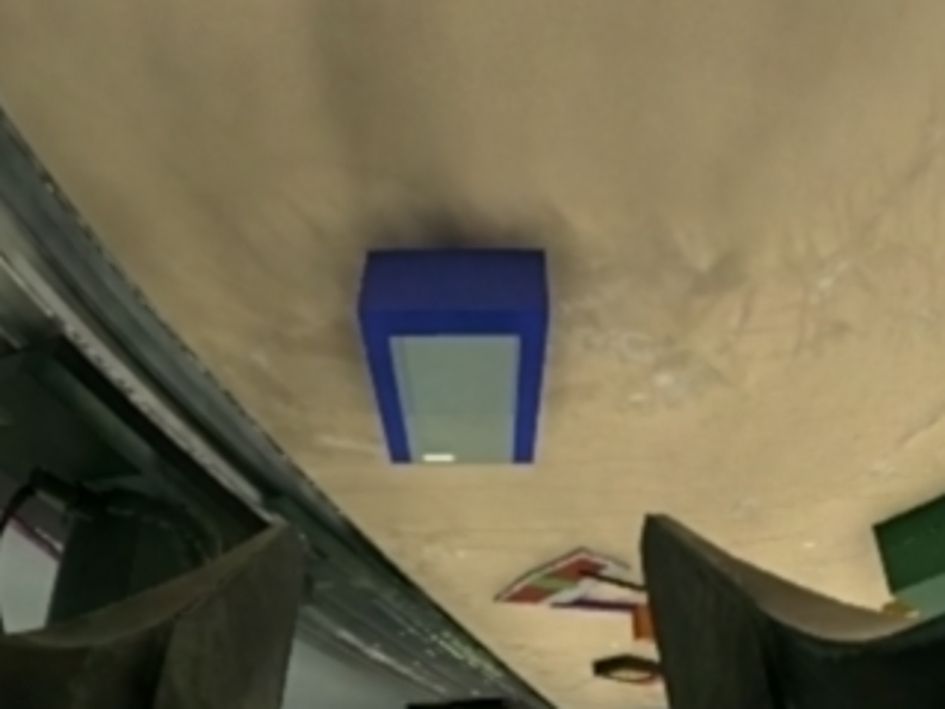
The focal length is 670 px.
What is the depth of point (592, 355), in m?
0.205
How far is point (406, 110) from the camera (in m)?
0.135
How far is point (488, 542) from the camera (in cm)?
31.9
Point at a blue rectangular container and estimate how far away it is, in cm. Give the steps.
Pixel: (423, 373)
Edge pixels: (366, 355), (545, 355)
Apparent span = 545 − 366 = 179 px
True span ≈ 4.6 cm
Depth = focal length × true span ÷ apparent span = 670 × 4.6 ÷ 179 = 17.2 cm
